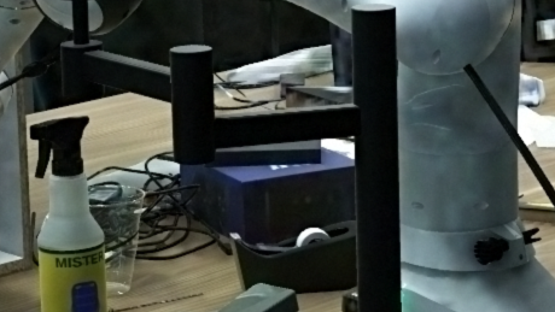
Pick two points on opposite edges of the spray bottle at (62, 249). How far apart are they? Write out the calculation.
Physical size ≈ 6.8 cm
Endpoints: (38, 251), (104, 248)
Apparent size = √((104 − 38)² + (251 − 248)²) = 66 px
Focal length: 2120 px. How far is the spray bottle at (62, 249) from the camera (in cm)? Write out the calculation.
Depth = focal length × physical size ÷ apparent size = 2120 × 6.8 ÷ 66 = 218.4 cm
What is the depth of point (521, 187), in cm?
286.6
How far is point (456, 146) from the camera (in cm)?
182.5
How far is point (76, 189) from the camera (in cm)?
218.4
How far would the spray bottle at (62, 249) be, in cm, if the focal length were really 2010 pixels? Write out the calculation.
Depth = focal length × physical size ÷ apparent size = 2010 × 6.8 ÷ 66 = 207.1 cm
